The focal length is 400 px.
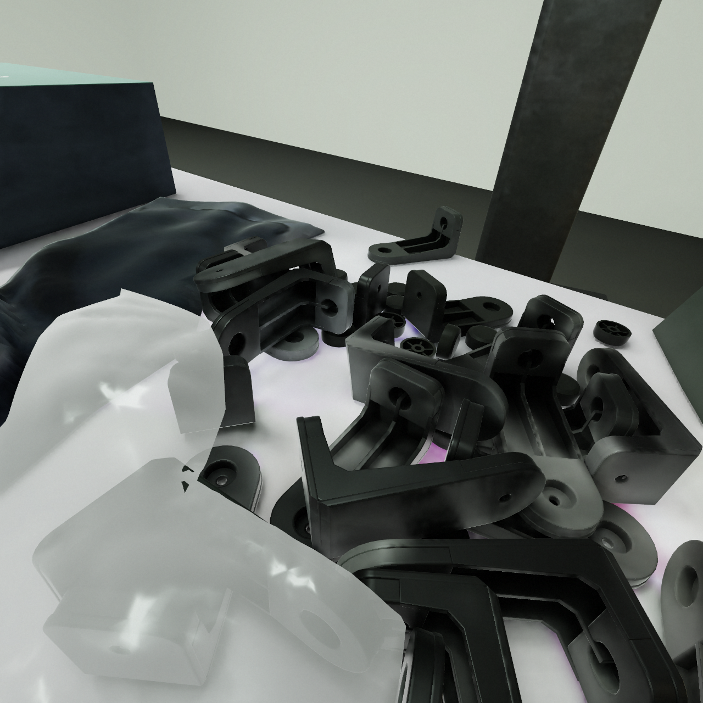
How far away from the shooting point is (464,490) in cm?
13.6

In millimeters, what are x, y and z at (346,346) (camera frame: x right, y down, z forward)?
(-2, -3, 209)

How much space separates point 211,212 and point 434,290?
29.2cm

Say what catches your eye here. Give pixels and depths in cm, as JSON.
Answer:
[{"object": "black bracket", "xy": [497, 494], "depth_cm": 14.3}, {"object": "dark grey plastic bracket", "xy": [387, 253], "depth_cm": 37.6}]

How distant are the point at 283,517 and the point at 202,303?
0.17m

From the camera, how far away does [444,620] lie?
0.12 metres

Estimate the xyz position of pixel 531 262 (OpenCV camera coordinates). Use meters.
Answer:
(0.322, -0.159, 0.721)

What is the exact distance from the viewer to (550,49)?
1.838 ft

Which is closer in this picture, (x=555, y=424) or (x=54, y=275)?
(x=555, y=424)

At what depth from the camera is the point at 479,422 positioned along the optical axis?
0.521ft

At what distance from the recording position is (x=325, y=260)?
0.26 m

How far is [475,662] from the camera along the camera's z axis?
0.10 meters

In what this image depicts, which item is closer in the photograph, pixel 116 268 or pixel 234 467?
pixel 234 467

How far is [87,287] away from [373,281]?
207 millimetres

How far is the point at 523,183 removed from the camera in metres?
0.66

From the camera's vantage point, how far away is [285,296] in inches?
9.88

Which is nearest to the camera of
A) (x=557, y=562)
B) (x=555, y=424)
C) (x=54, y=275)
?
(x=557, y=562)

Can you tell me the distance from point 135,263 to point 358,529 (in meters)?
0.28
